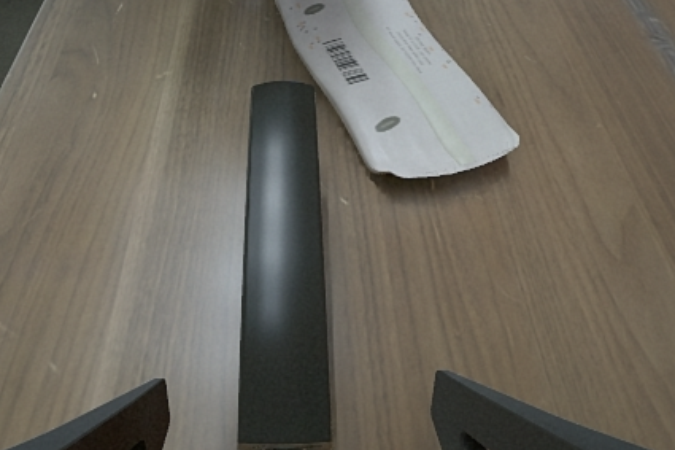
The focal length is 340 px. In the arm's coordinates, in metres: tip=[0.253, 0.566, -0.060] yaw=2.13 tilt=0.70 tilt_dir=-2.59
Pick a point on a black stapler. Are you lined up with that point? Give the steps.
Black stapler: at (288, 387)
Where the gripper would land if lowered straight down: (297, 397)
Offset right in the picture: about -0.003 m
Offset up in the picture: about 0.003 m
Picture right, in the arm's axes = (cos(yaw), sin(yaw)) = (cos(2.13), sin(2.13)) = (-0.531, 0.848)
Picture up, in the arm's axes = (-sin(yaw), cos(yaw)) = (-0.848, -0.531)
Move = offset right * picture right + offset up * picture up = -0.003 * (-0.531, 0.848) + 0.003 * (-0.848, -0.531) = (-0.001, -0.004) m
Target = tip + move = (0.253, 0.566) + (-0.001, -0.004) = (0.252, 0.562) m
Length of the move = sqrt((-0.001)^2 + (-0.004)^2) = 0.004 m
Lined up (within 0.02 m)? 0.004 < 0.02, so yes
